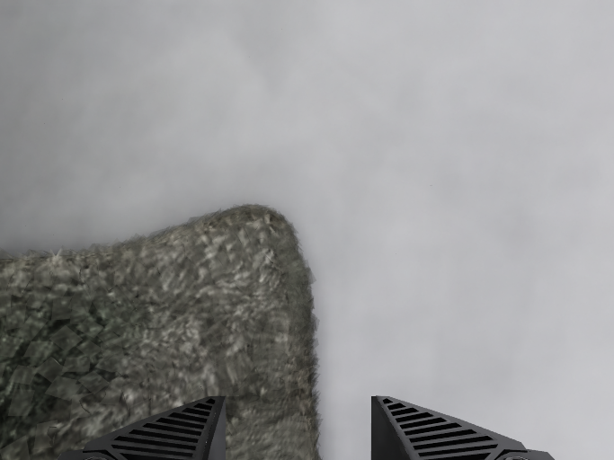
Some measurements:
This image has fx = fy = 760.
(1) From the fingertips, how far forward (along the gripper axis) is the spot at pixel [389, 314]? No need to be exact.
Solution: About 4 cm along the axis.
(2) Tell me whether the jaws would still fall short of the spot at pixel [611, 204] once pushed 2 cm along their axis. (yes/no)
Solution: yes
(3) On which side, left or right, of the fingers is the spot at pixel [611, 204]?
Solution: It's right for the spot at pixel [611, 204].
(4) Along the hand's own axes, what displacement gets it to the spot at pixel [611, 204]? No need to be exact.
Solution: Using the gripper's own axes, the move from the fingertips to the spot at pixel [611, 204] is 10 cm to the right, 6 cm up and 4 cm forward.
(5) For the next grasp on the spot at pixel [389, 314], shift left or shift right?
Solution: I'd say right.
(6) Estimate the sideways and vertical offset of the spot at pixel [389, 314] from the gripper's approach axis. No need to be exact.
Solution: Move the gripper 3 cm to the right and 3 cm up.
